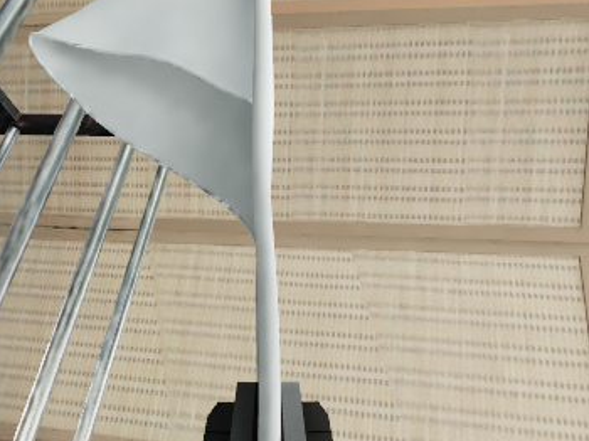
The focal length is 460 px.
[INFO] depth reading for the surface at (431, 423) (centimeters): 85.3
[INFO] sensor-to-white slipper at (184, 108) distance (centimeters): 21.5
[INFO] depth reading for the surface at (132, 288) (centimeters): 32.0
[INFO] the surface at (268, 324) observed depth (centimeters): 10.0
[INFO] the surface at (537, 332) distance to camera (centimeters): 90.4
